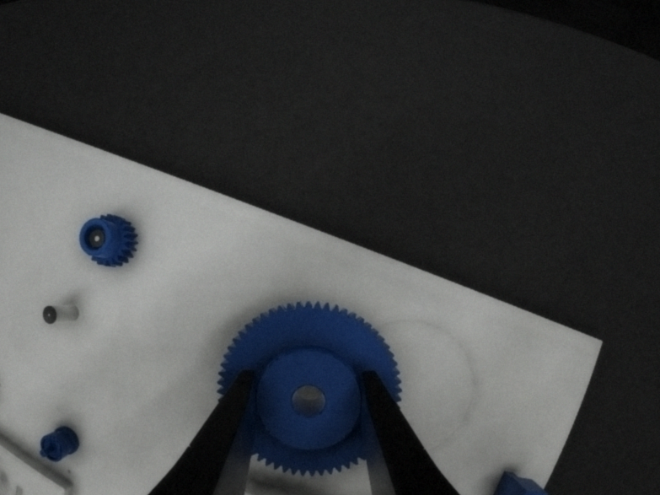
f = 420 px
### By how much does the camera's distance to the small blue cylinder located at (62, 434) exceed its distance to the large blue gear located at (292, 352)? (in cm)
3

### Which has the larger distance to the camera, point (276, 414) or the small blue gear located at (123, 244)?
small blue gear located at (123, 244)

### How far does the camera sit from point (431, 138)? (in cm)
19

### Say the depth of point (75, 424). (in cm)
16

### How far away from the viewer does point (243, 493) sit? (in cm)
11

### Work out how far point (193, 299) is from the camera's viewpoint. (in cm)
17

